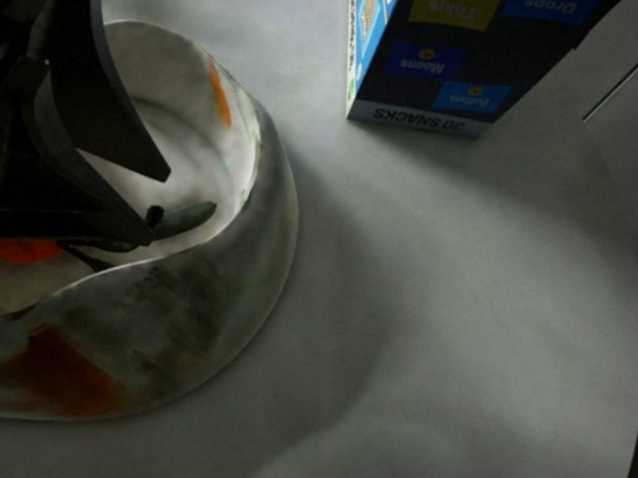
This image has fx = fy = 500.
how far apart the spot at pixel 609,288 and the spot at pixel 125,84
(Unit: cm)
about 49.7 cm
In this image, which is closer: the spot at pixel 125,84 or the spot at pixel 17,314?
the spot at pixel 17,314
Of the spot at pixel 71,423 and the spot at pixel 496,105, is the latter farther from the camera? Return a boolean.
true
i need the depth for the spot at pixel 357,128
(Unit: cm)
about 51.6 cm
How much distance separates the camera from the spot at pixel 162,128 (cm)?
about 46.2 cm
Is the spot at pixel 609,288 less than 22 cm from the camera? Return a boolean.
false
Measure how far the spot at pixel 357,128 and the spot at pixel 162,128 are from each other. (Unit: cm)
about 19.2 cm
